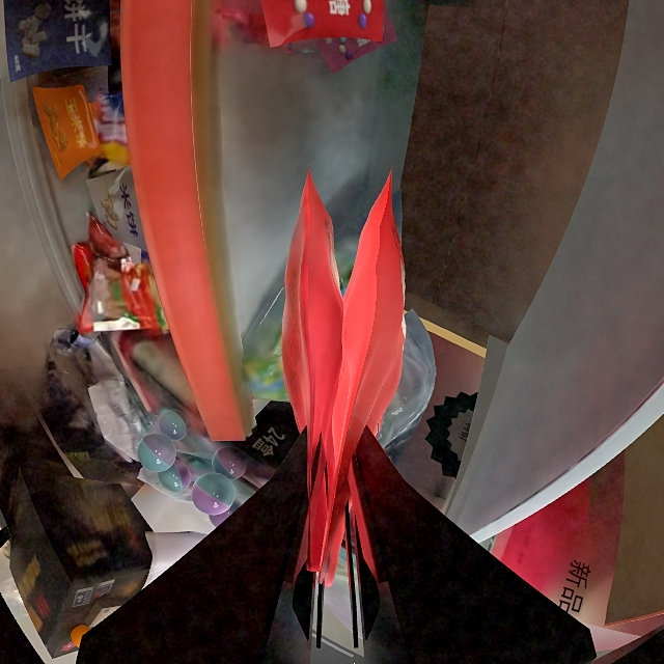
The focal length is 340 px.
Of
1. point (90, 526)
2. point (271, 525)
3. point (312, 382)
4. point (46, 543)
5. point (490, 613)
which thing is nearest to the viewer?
point (490, 613)

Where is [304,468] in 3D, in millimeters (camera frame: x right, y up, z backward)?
(-6, -28, -65)

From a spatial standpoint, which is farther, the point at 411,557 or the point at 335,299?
the point at 335,299

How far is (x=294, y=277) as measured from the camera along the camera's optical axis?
12.3cm

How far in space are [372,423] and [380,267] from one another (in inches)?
1.95

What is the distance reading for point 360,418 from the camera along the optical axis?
0.076 meters

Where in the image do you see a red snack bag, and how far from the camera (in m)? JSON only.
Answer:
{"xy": [370, 343], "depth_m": 0.080}

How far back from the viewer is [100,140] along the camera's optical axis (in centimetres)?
32.5

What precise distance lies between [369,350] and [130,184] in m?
0.495

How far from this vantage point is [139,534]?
16.62 inches

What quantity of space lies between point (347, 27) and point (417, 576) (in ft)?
0.744

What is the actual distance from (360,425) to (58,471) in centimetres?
65.0

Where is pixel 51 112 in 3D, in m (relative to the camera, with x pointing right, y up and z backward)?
(-0.357, 0.279, -0.253)

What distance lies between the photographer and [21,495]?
11.50 inches

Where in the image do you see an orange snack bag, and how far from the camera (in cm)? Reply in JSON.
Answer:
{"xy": [65, 131], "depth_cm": 28.0}

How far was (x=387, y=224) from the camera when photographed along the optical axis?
13.1cm

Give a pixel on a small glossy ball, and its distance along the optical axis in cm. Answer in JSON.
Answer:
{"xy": [172, 419], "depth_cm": 47.9}

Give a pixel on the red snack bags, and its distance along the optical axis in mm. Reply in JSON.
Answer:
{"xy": [131, 286], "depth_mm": 493}

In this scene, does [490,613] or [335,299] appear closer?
[490,613]

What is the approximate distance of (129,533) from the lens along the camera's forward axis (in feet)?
1.322

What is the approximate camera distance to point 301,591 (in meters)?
0.064
